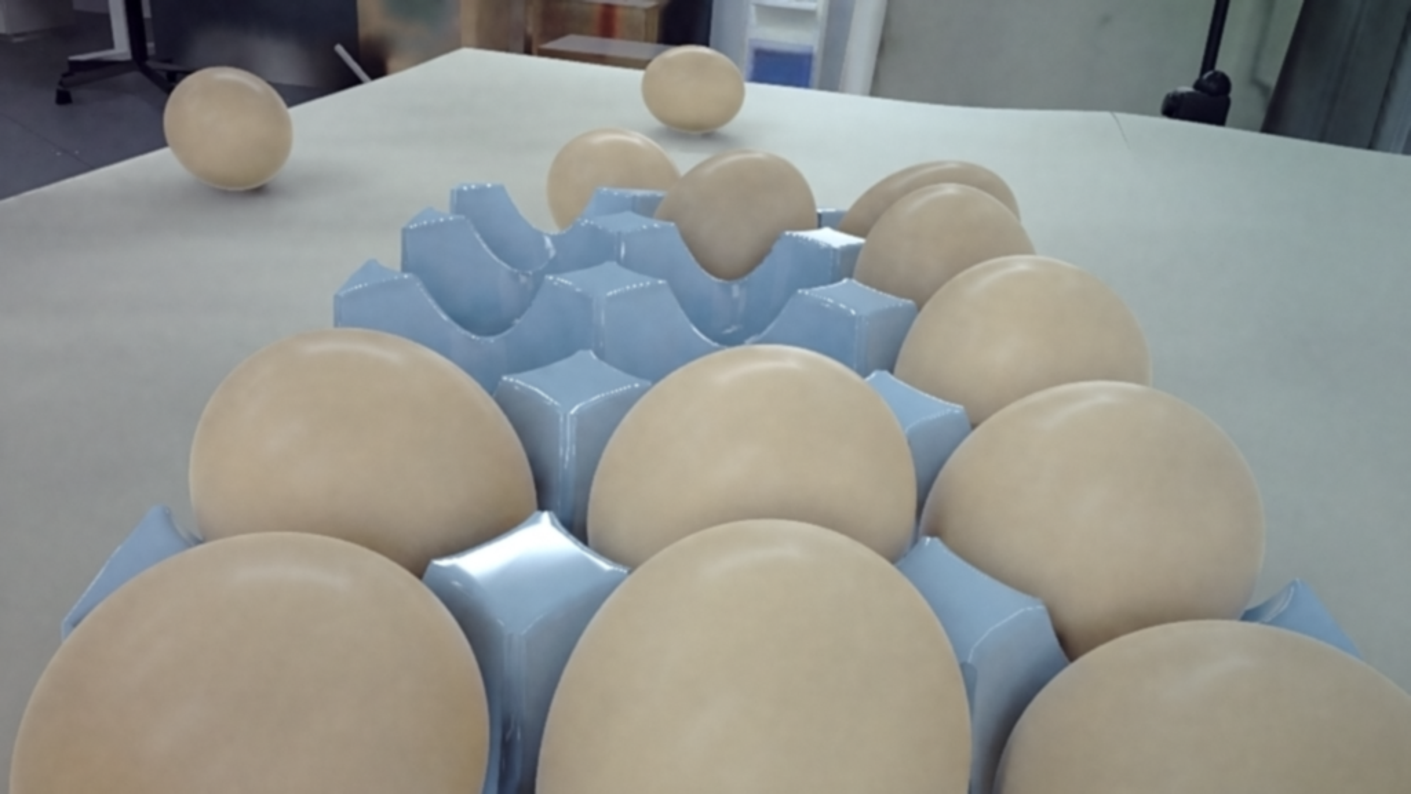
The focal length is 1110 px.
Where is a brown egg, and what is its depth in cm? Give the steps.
Position in the image: (248, 119)
Opposite edges: (186, 170), (270, 87)
Apparent size = √((270 − 186)² + (170 − 87)²) = 118 px
Actual size ≈ 4.0 cm
Depth = focal length × actual size / apparent size = 1110 × 4.0 / 118 = 37.6 cm
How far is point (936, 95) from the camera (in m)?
1.327
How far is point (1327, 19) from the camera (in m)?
0.992
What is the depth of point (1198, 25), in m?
1.189
